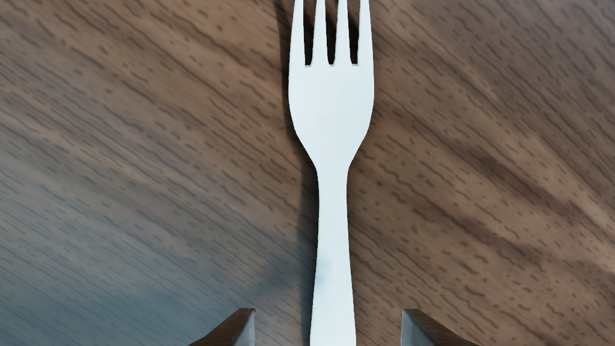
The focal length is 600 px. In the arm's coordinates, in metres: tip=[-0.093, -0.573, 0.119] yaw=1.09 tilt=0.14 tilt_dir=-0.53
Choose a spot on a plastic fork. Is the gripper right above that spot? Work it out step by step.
Plastic fork: pixel (319, 96)
Going straight down, the gripper lands at: (325, 256)
Error right in the picture ≈ -0.003 m
Error up in the picture ≈ 0.057 m
Picture right, in the arm's axes = (cos(yaw), sin(yaw)) = (cos(1.09), sin(1.09)) = (0.462, 0.887)
Picture up, in the arm's axes = (-sin(yaw), cos(yaw)) = (-0.887, 0.462)
Move = error right × picture right + error up × picture up = -0.003 × (0.462, 0.887) + 0.057 × (-0.887, 0.462) = (-0.052, 0.024) m
Goal = tip + move = (-0.093, -0.573) + (-0.052, 0.024) = (-0.145, -0.549) m
Distance to move = √((-0.052)² + 0.024²) = 0.057 m
Lined up (within 0.02 m)? 0.057 ≥ 0.02, so no
